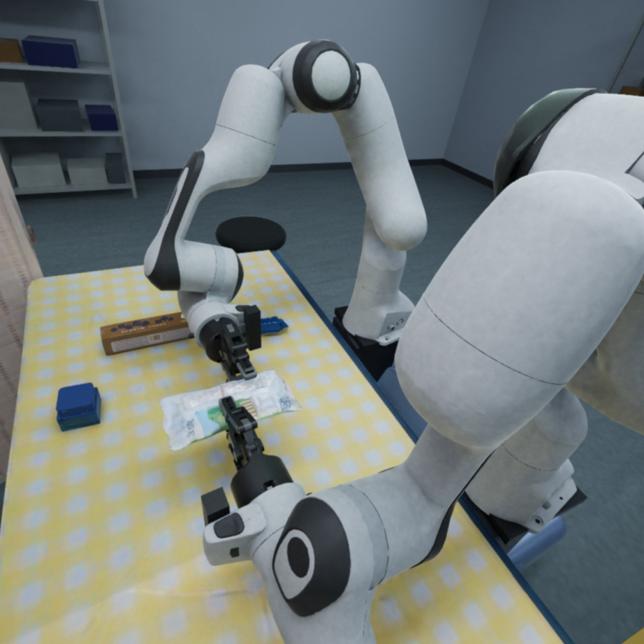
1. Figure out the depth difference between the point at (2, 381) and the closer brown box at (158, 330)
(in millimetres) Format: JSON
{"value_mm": 251}
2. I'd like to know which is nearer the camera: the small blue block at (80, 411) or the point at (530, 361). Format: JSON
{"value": "point at (530, 361)"}
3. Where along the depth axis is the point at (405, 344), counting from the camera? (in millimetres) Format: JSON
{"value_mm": 279}
